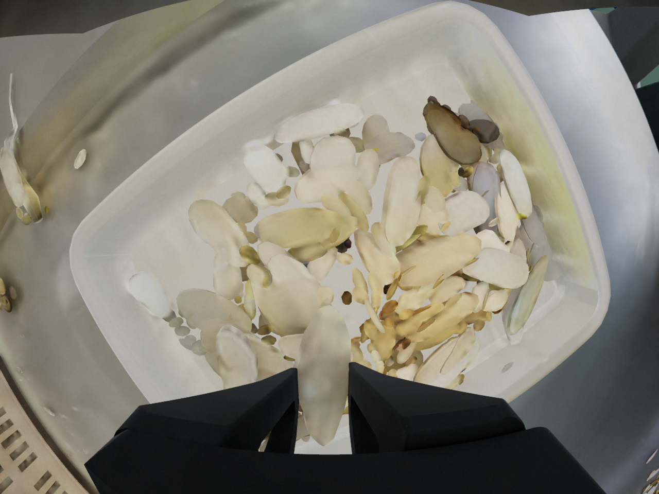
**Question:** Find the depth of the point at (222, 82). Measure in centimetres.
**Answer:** 15.6

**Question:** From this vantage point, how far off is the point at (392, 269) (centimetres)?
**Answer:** 13.3

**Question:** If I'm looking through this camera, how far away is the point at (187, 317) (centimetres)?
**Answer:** 15.0

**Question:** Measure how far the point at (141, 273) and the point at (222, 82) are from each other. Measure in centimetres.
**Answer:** 11.5

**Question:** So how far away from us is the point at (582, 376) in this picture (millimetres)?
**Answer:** 181

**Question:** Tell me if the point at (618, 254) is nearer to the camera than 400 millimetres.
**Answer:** Yes.

